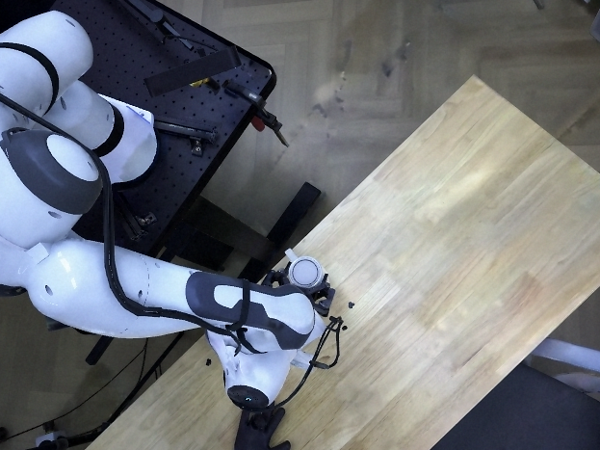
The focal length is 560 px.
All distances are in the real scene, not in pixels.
The straight-line distance between the spot at pixel x=312, y=324 and the spot at pixel x=352, y=157 is 1.26 metres.
The straight-line distance between the spot at pixel x=563, y=330 and the spot at pixel x=507, y=121 is 0.84 metres.
The straight-line distance between the spot at pixel x=382, y=285 and the spot at pixel x=535, y=422 is 0.50 metres.
The distance from the camera to the spot at pixel x=563, y=330 is 1.76 metres.
The spot at pixel x=382, y=285 has a depth from the camera of 1.24 metres.
Comparing the spot at pixel x=259, y=3 with the spot at pixel x=312, y=324, the object at greater depth is the spot at pixel x=259, y=3.
Relative to the camera, the spot at pixel x=507, y=121 sits at a depth of 1.26 metres.
